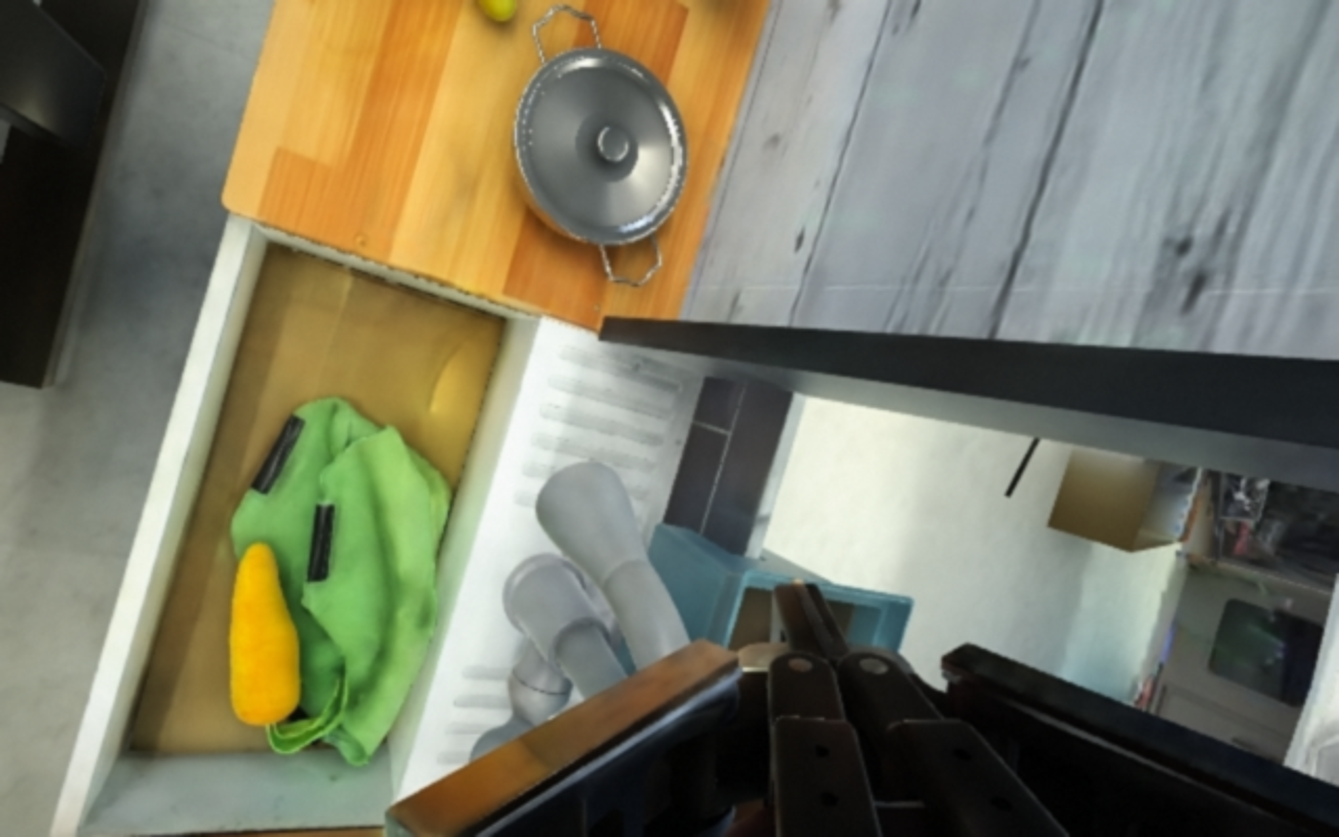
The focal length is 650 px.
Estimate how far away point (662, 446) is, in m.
0.427
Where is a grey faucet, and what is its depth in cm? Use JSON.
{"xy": [591, 499], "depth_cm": 24.4}
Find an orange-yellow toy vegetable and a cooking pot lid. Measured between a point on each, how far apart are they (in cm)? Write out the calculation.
Orange-yellow toy vegetable: at (264, 691), depth ≈ 37.8 cm
Cooking pot lid: at (591, 99), depth ≈ 34.0 cm
Difference in the image plane ≈ 38.0 cm
Depth difference = 37.8 − 34.0 = 3.8 cm
Total distance = √(difference in the image plane² + depth difference²) = √(38.0² + 3.8²) = 38.2 cm
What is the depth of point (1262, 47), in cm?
16.8
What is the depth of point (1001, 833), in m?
0.074
